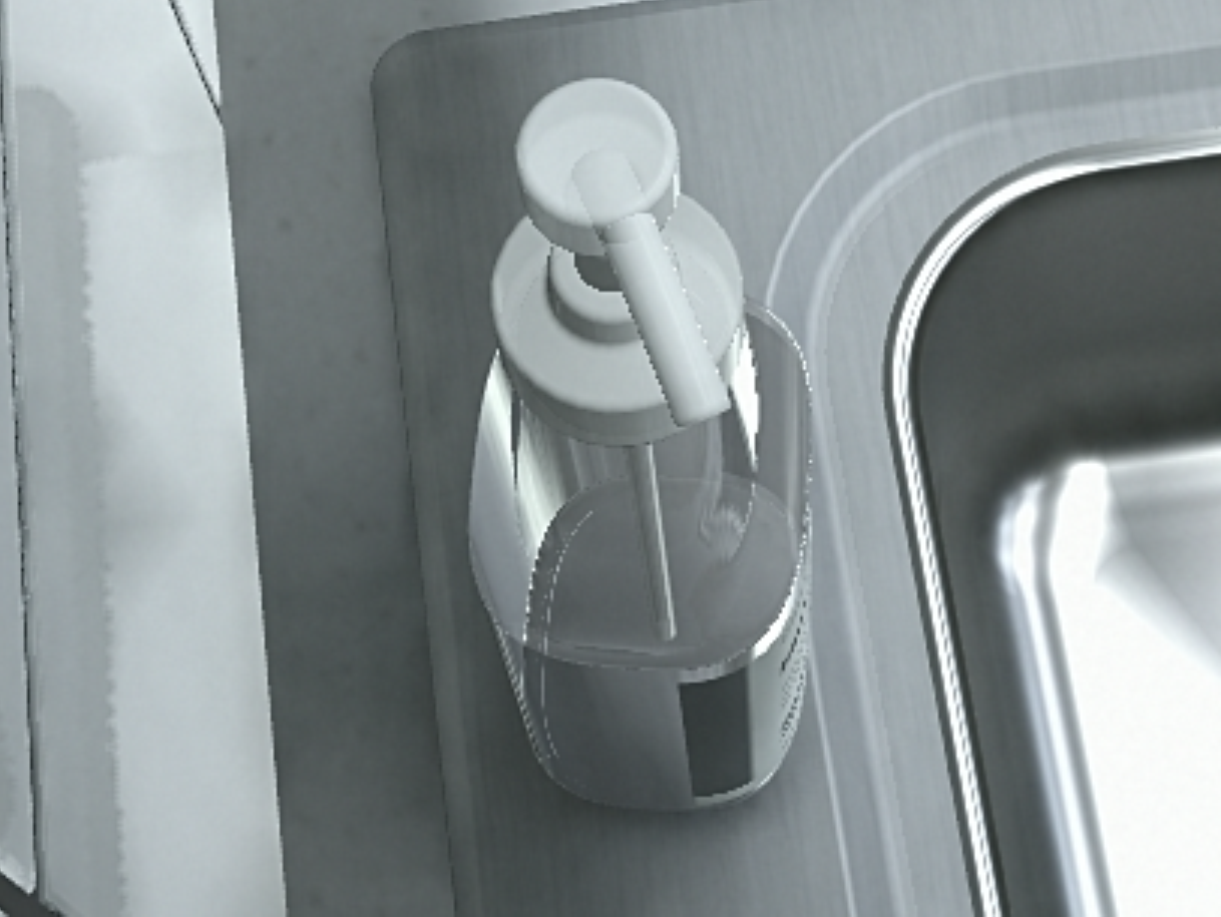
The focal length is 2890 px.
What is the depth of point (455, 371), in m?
0.579
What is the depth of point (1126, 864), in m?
0.659
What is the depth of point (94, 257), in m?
0.434
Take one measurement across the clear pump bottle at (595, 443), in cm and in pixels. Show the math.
Actual span ≈ 5.3 cm
Endpoints: (475, 441), (814, 449)
Apparent span = √((814 - 475)² + (449 - 441)²) = 339 px
